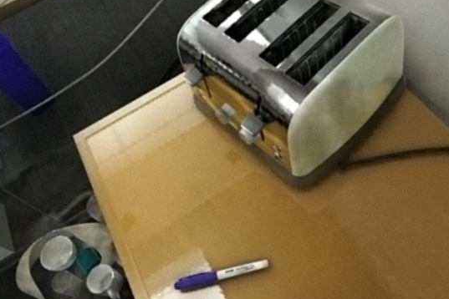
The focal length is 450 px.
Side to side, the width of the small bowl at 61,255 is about 0.12 m.
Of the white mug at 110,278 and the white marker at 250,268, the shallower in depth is the white marker.
